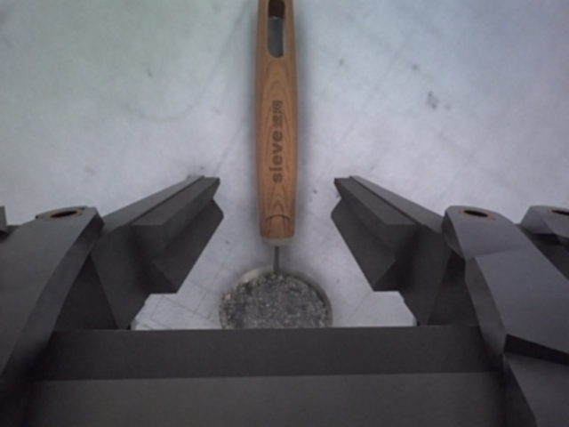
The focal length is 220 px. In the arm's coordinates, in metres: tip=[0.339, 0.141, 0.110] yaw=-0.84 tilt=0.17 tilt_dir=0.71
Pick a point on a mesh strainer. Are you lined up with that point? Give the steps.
Mesh strainer: pixel (268, 100)
Where the gripper would land: (277, 192)
Offset right in the image ~ -0.005 m
Offset up in the image ~ 0.045 m
Image right, in the arm's axes = (cos(yaw), sin(yaw)) = (cos(-0.84), sin(-0.84)) = (0.667, -0.745)
Image up, in the arm's axes = (-sin(yaw), cos(yaw)) = (0.745, 0.667)
Move = offset right * image right + offset up * image up = -0.005 * (0.667, -0.745) + 0.045 * (0.745, 0.667) = (0.030, 0.034) m
New position = tip + move = (0.339, 0.141) + (0.030, 0.034) = (0.369, 0.175) m
Length of the move = sqrt(0.030**2 + 0.034**2) = 0.045 m
Lined up (within 0.02 m)? 0.045 >= 0.02, so no
